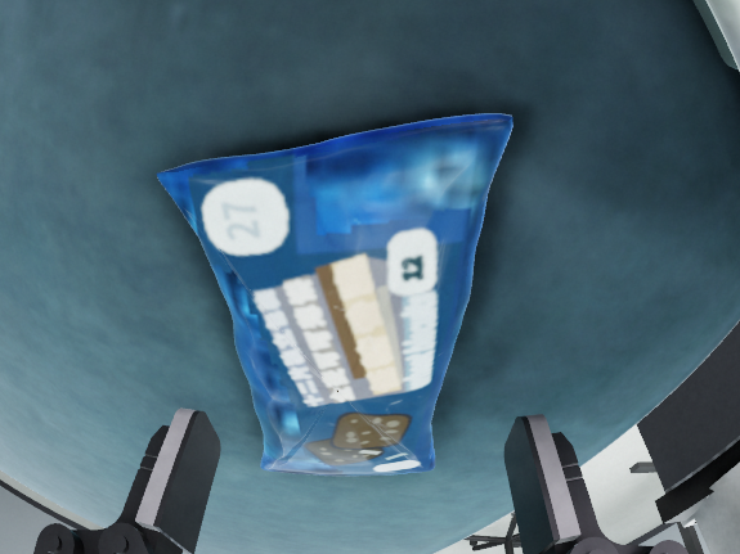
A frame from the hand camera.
Estimate depth: the point at x=534, y=527. [centimetres] Reply in plain English.
7.8 cm or so.
What's the range from the camera to the point at x=668, y=271 (centimetres)? Reply in plain English.
About 9.5 cm.
I'm wondering how far the point at x=668, y=271 is from the point at x=668, y=499. [centimetres] Reply in plain English.
About 24.9 cm.
dist the point at x=107, y=450 to the point at x=534, y=527 (centimetres)? Reply in plain English.
Around 20.9 cm, point to point.
Using depth, how far is the point at x=326, y=390 from the point at x=263, y=41 (centimetres)? Reply in plain English.
My estimate is 7.8 cm.
